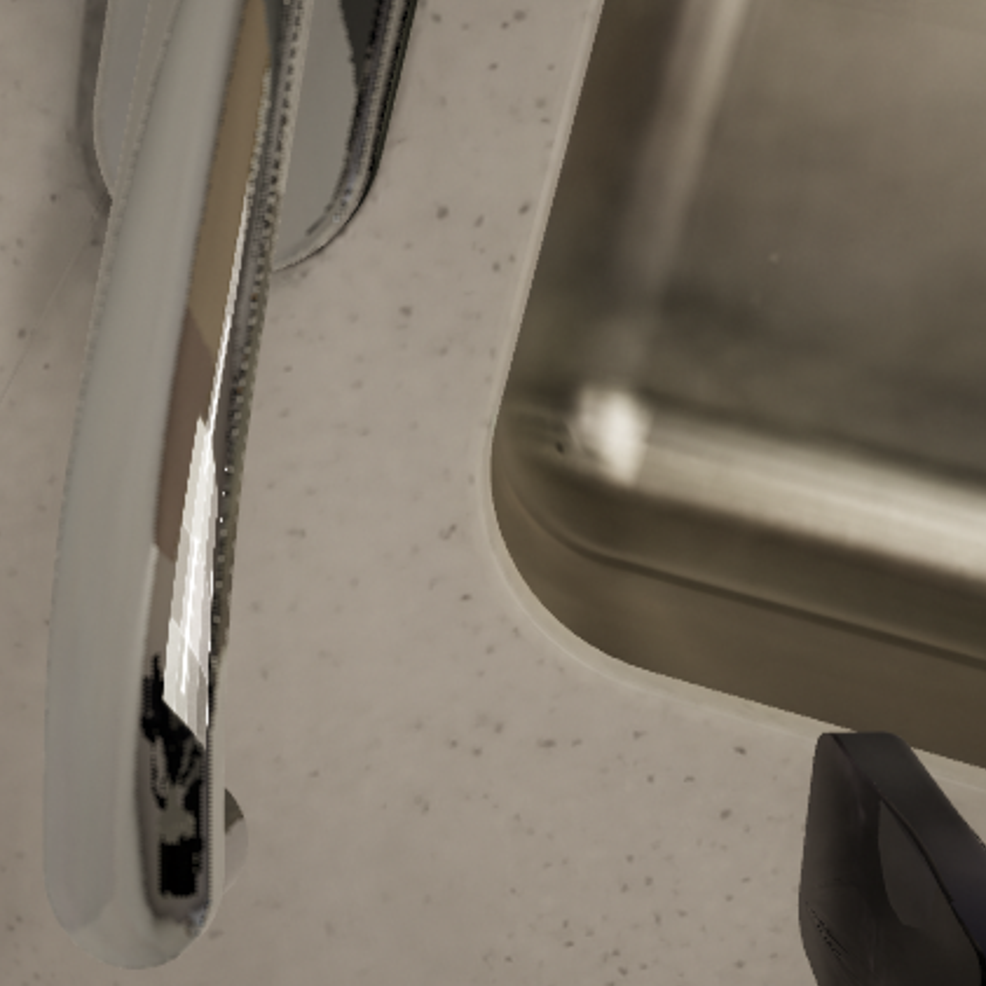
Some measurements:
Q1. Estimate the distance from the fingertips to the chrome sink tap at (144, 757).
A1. Distance is 74 millimetres.

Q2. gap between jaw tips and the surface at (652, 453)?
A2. Estimated at 347 millimetres.

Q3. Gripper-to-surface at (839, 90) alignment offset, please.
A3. 142 millimetres right and 34 millimetres up to line up with the surface at (839, 90).

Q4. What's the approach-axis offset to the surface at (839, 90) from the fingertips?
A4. That'd be 324 millimetres.

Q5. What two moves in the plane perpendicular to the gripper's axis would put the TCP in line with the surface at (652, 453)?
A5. In the gripper's frame, pointing the fingers straight at the surface at (652, 453) calls for a shift of 101 millimetres right and 65 millimetres down.

